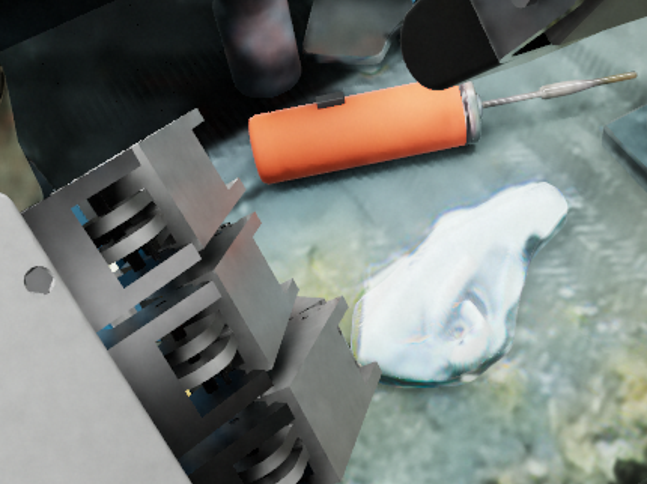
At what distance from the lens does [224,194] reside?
0.23 m

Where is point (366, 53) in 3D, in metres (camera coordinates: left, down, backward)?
(-0.026, -0.112, -0.538)

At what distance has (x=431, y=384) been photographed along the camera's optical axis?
0.40 m

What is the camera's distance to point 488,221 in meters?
0.42

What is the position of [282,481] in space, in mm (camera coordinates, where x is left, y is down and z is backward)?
(9, 52, -192)

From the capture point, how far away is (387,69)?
535 mm

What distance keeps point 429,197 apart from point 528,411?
13.4 centimetres

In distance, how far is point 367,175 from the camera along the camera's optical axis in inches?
19.11

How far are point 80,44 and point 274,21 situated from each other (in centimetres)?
16.4

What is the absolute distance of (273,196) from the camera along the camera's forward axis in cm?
48.6

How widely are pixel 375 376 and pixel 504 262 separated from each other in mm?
183

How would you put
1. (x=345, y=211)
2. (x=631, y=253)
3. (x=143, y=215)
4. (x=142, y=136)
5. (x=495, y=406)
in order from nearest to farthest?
(x=143, y=215)
(x=495, y=406)
(x=631, y=253)
(x=345, y=211)
(x=142, y=136)

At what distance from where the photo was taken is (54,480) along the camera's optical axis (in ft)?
0.53

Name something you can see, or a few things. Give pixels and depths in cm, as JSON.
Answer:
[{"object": "dark grey bottle", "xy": [236, 9], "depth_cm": 48.8}, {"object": "white crumpled rag", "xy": [431, 338], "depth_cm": 39.3}]

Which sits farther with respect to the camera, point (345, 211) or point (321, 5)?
point (321, 5)

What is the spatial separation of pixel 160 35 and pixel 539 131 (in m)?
0.26

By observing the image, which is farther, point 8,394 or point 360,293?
point 360,293

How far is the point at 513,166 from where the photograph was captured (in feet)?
1.56
